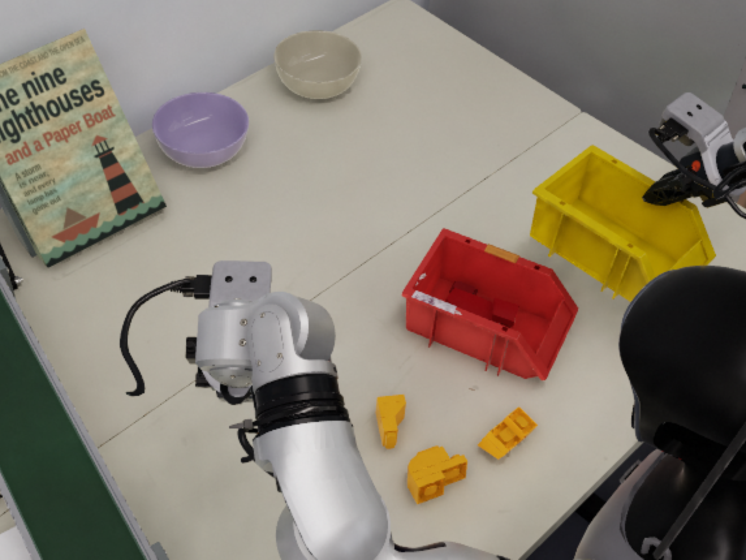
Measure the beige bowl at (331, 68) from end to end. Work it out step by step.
True size ≈ 13.1 cm
Edge pixels: (274, 64), (360, 64)
Apparent size = 360 − 274 = 86 px
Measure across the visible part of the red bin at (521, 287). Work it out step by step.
True size ≈ 19.3 cm
Edge pixels: (412, 275), (564, 339)
Apparent size = √((564 − 412)² + (339 − 275)²) = 165 px
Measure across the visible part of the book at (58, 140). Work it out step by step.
True size ≈ 24.6 cm
Edge pixels: (16, 56), (107, 236)
Apparent size = √((107 − 16)² + (236 − 56)²) = 202 px
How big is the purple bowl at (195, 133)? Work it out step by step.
True size ≈ 13.0 cm
Edge pixels: (152, 130), (247, 130)
Apparent size = 247 − 152 = 95 px
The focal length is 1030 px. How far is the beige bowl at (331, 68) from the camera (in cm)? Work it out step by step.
Distance from the camera = focal length × true size ÷ apparent size = 1030 × 13.1 ÷ 86 = 156.9 cm
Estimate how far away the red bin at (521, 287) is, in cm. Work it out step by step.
Distance from the camera = focal length × true size ÷ apparent size = 1030 × 19.3 ÷ 165 = 120.5 cm
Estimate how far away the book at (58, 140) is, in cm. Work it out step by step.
Distance from the camera = focal length × true size ÷ apparent size = 1030 × 24.6 ÷ 202 = 125.4 cm
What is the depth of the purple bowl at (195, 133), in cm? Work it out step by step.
Distance from the camera = focal length × true size ÷ apparent size = 1030 × 13.0 ÷ 95 = 140.9 cm
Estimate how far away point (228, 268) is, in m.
0.861
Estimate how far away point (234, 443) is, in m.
1.122
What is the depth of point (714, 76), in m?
1.641
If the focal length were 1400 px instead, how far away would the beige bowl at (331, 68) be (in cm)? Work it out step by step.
Distance from the camera = focal length × true size ÷ apparent size = 1400 × 13.1 ÷ 86 = 213.3 cm
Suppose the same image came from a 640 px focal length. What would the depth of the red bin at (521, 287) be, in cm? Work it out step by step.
Distance from the camera = focal length × true size ÷ apparent size = 640 × 19.3 ÷ 165 = 74.9 cm
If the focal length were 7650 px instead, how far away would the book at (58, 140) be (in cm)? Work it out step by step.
Distance from the camera = focal length × true size ÷ apparent size = 7650 × 24.6 ÷ 202 = 931.6 cm
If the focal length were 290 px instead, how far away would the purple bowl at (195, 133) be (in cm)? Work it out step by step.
Distance from the camera = focal length × true size ÷ apparent size = 290 × 13.0 ÷ 95 = 39.7 cm
